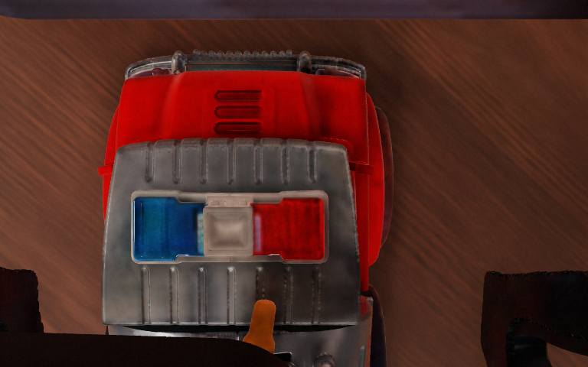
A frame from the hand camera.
- range to point x=478, y=154: 16.5 centimeters.
- camera range to point x=338, y=56: 16.3 centimeters.
- farther of point x=415, y=196 and point x=262, y=164: Point x=415, y=196.
- point x=415, y=196 distance from point x=262, y=164: 7.6 centimeters.
- depth at point x=100, y=141: 16.3 centimeters.
